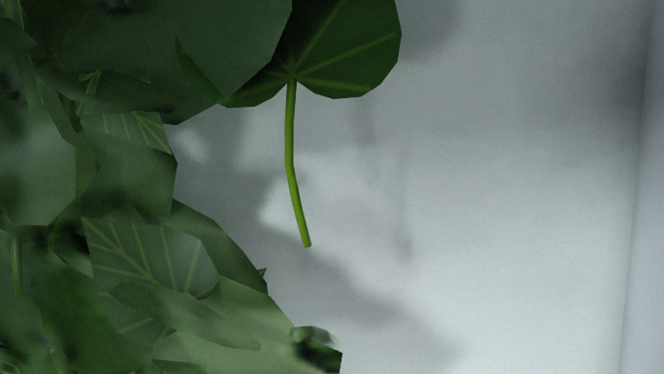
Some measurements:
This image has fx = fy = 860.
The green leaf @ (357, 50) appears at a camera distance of 28.2 cm.
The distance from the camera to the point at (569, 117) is 36.2 cm.
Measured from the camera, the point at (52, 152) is 29.4 cm away.
